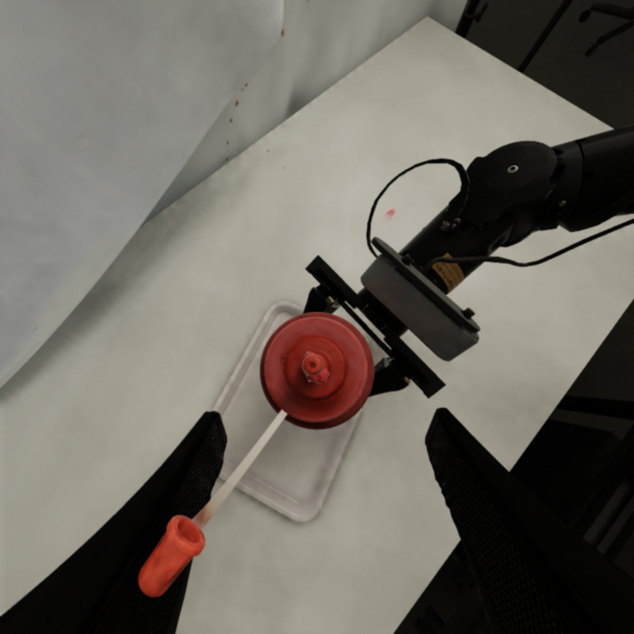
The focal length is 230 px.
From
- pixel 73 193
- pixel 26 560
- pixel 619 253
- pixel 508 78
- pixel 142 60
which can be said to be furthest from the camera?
pixel 508 78

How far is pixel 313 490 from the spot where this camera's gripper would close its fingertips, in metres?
0.287

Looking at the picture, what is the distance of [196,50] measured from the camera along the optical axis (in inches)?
9.29

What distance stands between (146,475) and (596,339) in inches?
27.93

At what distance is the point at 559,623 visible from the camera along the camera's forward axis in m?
0.047

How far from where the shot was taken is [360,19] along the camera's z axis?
0.433 meters

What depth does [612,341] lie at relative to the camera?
110.7 cm

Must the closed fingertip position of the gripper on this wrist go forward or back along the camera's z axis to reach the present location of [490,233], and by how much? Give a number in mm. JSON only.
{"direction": "forward", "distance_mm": 75}

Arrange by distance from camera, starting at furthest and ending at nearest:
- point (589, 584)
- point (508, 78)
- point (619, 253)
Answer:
point (508, 78) → point (619, 253) → point (589, 584)

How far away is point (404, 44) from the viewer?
0.523m

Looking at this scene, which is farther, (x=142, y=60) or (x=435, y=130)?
(x=435, y=130)

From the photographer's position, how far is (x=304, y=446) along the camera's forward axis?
0.325 meters

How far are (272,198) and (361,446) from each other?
443 millimetres

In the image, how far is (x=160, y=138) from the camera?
0.262 meters

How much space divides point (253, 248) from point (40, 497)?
1.519 feet

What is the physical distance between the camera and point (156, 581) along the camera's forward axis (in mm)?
48

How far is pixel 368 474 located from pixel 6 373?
0.511m

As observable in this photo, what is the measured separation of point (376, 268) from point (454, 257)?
8.3cm

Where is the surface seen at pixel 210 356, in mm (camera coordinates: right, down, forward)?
(-166, 61, 357)

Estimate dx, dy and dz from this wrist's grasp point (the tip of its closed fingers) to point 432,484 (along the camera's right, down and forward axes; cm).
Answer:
(15.6, 18.6, 22.0)

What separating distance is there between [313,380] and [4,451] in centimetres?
53.4

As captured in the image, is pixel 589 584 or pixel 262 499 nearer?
pixel 589 584

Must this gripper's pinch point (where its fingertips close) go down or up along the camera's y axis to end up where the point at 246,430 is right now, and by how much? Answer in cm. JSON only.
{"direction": "down", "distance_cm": 11.8}

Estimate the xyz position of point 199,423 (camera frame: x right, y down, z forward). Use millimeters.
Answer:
(-44, 40, 86)

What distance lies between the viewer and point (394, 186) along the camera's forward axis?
0.432 metres

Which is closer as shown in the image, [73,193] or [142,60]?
[142,60]

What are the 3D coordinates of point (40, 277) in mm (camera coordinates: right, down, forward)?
(-322, -46, 266)
